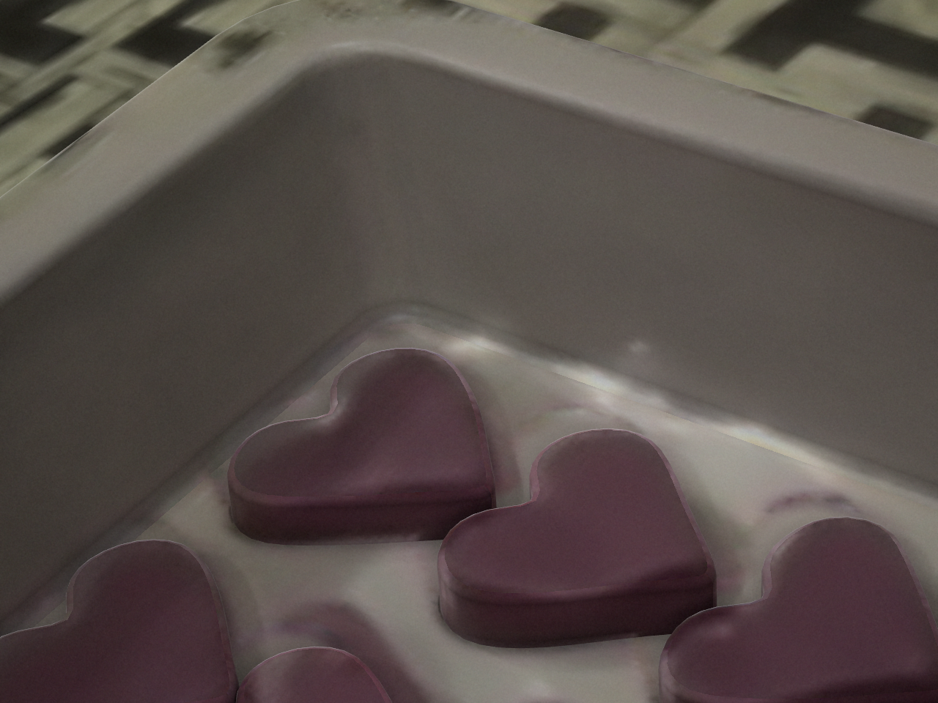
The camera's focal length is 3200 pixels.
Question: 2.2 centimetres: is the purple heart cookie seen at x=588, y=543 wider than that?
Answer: yes

